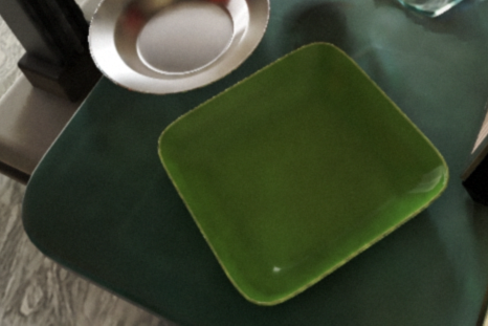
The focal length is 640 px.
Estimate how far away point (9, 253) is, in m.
1.376
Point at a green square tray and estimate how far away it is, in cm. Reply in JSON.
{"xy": [328, 168], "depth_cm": 61.1}
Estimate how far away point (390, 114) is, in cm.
60.4
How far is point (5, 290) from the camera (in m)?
1.326
